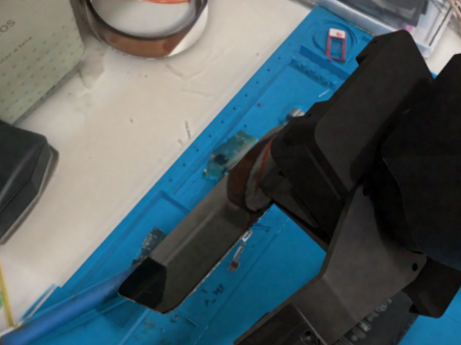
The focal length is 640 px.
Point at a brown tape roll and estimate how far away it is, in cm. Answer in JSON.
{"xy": [116, 42], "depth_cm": 47.1}
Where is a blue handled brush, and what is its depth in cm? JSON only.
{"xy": [8, 336], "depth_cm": 36.4}
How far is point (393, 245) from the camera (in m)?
0.242
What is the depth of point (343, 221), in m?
0.225
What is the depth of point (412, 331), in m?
0.423
